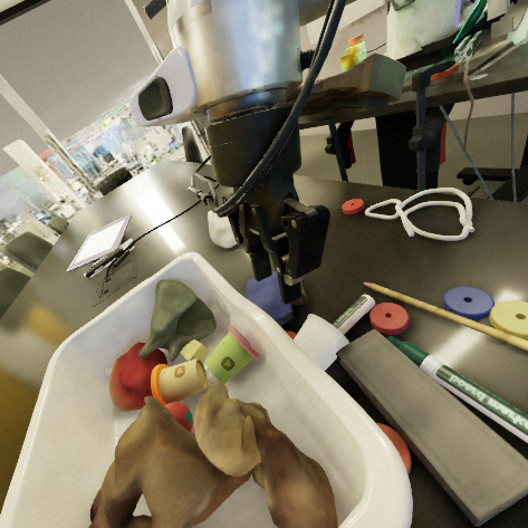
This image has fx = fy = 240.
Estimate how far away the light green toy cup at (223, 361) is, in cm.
28.1
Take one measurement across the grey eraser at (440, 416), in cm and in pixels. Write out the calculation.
True span ≈ 5.3 cm
Edges: (409, 448), (458, 399)
Span in pixels = √((458 − 409)² + (448 − 399)²) = 69 px
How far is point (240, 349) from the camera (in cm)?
28.2
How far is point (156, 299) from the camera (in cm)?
36.3
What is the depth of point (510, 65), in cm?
37.6
